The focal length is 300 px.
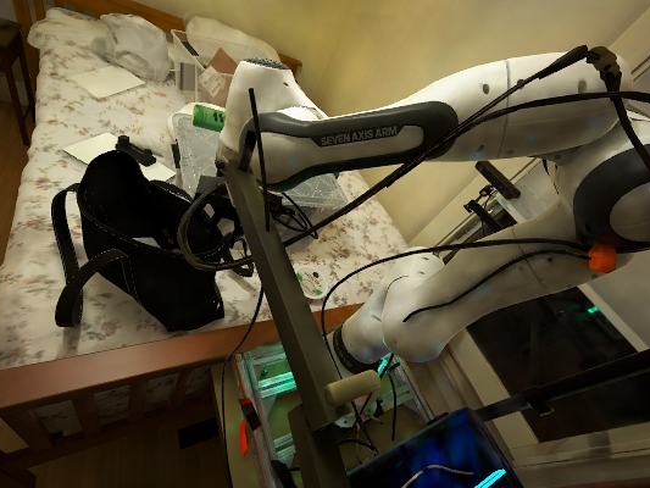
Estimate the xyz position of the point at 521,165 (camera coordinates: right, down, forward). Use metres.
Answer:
(0.764, -0.310, 1.228)

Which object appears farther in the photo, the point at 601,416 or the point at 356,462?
the point at 601,416

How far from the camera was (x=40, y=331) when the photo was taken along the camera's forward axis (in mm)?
597

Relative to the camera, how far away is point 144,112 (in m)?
1.26

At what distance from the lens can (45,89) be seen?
106.7 centimetres

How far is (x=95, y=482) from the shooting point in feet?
3.34

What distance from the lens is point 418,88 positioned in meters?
1.68

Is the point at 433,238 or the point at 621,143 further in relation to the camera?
the point at 433,238

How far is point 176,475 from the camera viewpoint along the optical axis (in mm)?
1139

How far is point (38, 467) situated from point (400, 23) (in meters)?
2.71

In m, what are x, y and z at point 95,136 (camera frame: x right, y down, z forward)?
(-0.867, -0.407, 1.047)

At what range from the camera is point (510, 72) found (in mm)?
326

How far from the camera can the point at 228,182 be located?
28.9cm

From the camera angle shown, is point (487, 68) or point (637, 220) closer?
point (637, 220)

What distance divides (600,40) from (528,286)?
3.793 feet

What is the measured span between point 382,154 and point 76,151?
3.652 ft

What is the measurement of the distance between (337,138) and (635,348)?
1.19m

